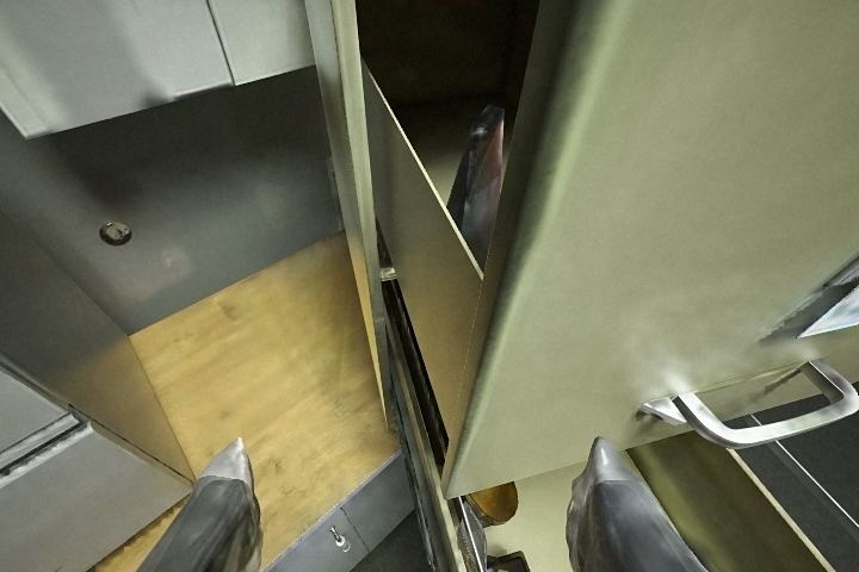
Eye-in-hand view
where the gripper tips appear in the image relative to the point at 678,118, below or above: Below.
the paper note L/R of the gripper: Right.
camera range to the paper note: 14.0 centimeters.
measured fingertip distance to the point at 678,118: 8.6 centimeters.
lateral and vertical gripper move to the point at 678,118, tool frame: 4.6 centimeters to the right, 7.2 centimeters up.
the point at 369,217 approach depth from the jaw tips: 27.5 centimeters.
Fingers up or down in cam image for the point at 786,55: Up.
